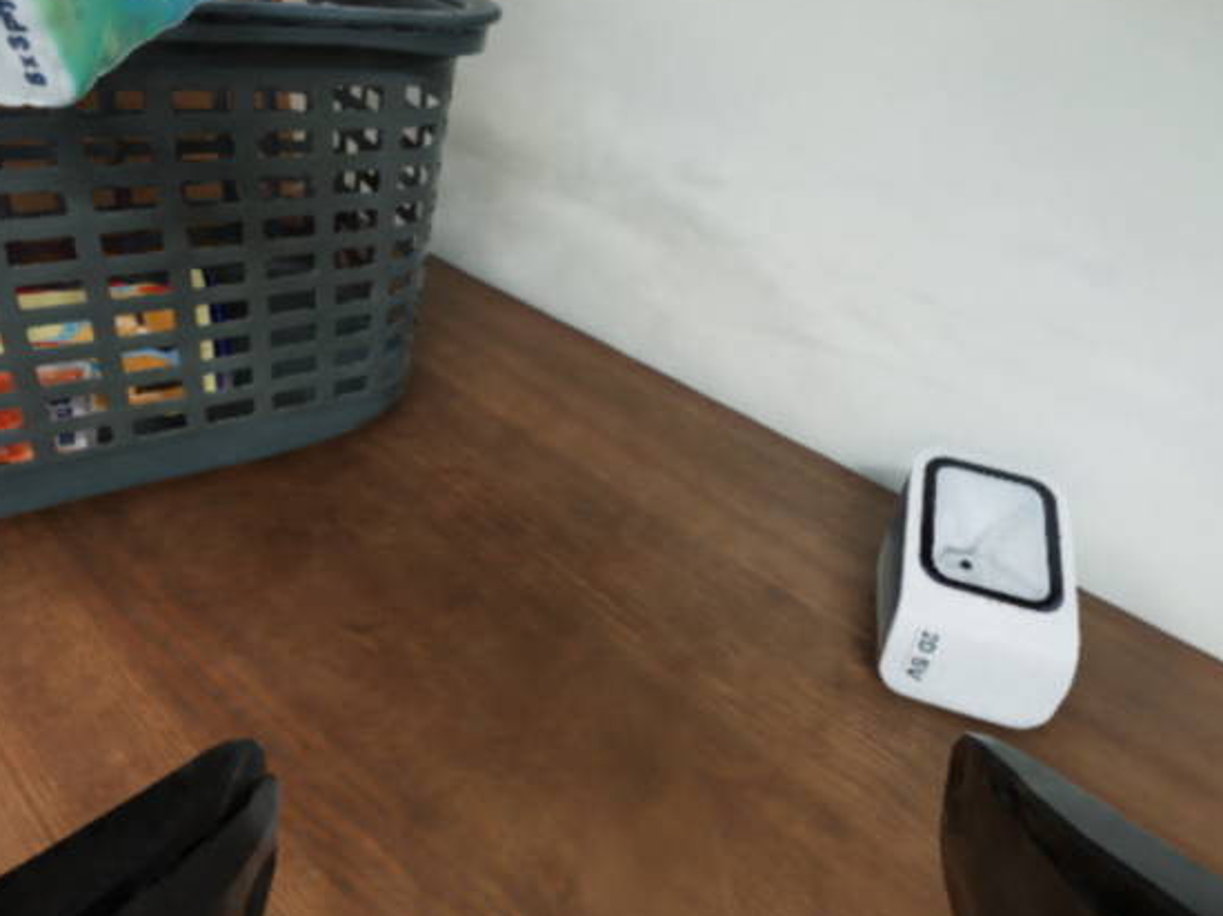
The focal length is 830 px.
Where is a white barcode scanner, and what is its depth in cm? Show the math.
Location: (1006, 543)
Edges: (953, 710), (1014, 465)
Span in pixels = sqrt((1014 - 953)^2 + (710 - 465)^2) = 252 px
Actual span ≈ 14.0 cm
Distance = focal length * actual span / span in pixels = 830 * 14.0 / 252 = 46.1 cm
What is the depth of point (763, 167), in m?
0.576
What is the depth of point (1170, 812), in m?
0.400
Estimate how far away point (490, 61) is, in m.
0.700
